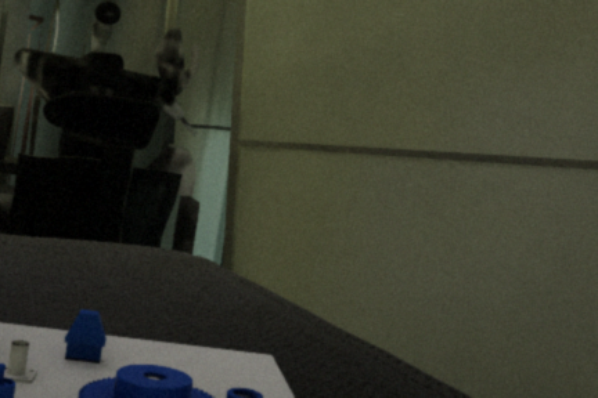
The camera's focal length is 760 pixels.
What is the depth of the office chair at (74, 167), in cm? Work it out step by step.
Physical size ≈ 44.0 cm
Edge pixels: (18, 159), (179, 182)
Size in pixels = √((179 − 18)² + (182 − 159)²) = 163 px
Depth = focal length × physical size ÷ size in pixels = 760 × 44.0 ÷ 163 = 205.2 cm
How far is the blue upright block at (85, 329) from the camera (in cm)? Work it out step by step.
Physical size ≈ 2.8 cm
Edge pixels: (82, 361), (88, 311)
Size in pixels = √((88 − 82)² + (361 − 311)²) = 50 px
Depth = focal length × physical size ÷ size in pixels = 760 × 2.8 ÷ 50 = 42.6 cm
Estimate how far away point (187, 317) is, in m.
0.585
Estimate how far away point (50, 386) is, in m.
0.360
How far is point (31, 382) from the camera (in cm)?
35.9
